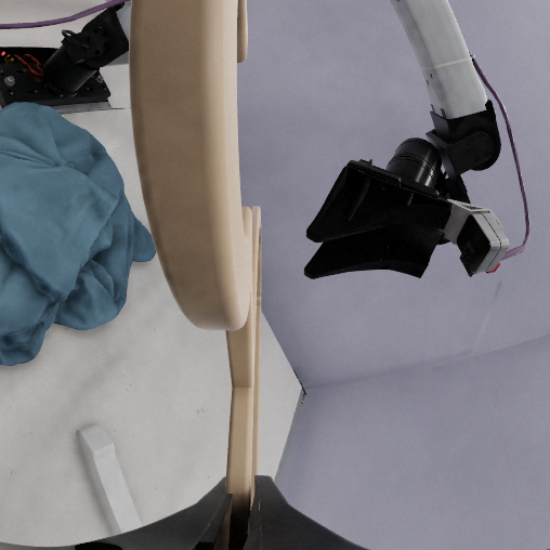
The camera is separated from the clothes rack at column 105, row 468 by 0.263 m.
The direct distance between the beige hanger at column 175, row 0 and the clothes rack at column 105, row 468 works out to 0.359 m.
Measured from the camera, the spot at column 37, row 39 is 0.324 m away.
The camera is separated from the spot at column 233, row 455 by 0.078 m.
